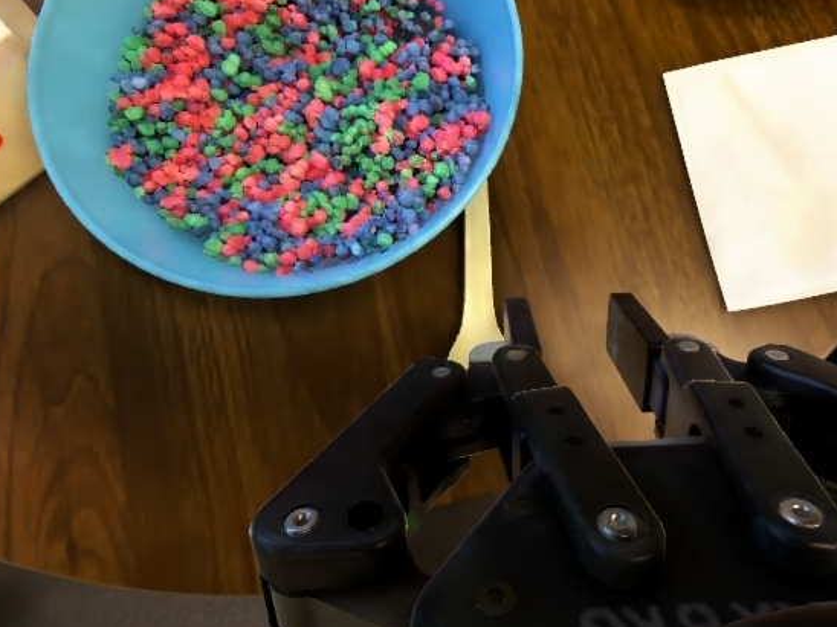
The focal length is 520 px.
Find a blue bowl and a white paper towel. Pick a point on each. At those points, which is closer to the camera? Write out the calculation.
Blue bowl: pixel (67, 72), depth ≈ 19.3 cm
White paper towel: pixel (767, 153), depth ≈ 25.0 cm
Depths: 19.3 < 25.0
Answer: blue bowl
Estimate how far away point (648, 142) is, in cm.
25.3
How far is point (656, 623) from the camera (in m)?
0.064
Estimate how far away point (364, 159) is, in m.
0.202
